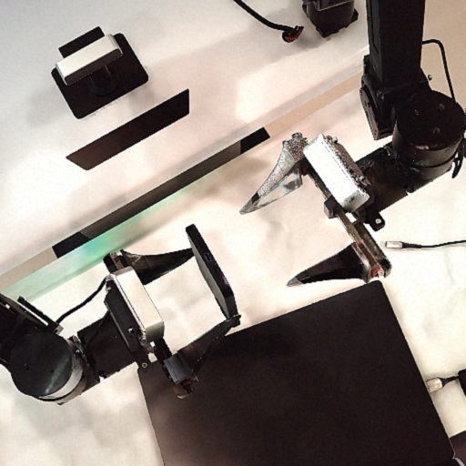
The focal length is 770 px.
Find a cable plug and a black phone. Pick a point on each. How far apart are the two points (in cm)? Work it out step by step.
Cable plug: pixel (389, 245), depth: about 97.3 cm
Black phone: pixel (218, 284), depth: about 71.3 cm
Offset in the image plane: about 21.2 cm
Depth offset = 97.3 - 71.3 = 26.0 cm
Distance = sqrt(offset in the image plane^2 + depth offset^2) = sqrt(21.2^2 + 26.0^2) = 33.5 cm
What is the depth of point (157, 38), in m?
1.031
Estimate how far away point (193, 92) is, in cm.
100.2
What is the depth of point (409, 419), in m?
0.891
